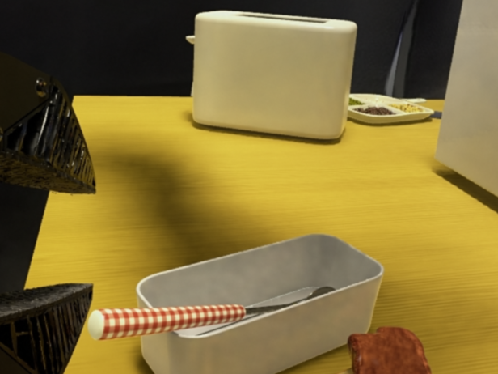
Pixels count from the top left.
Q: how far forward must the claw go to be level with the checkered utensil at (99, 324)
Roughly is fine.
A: About 4 centimetres.
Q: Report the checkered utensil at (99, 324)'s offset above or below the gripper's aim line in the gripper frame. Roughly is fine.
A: Down 4 centimetres.
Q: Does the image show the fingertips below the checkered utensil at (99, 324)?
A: No.
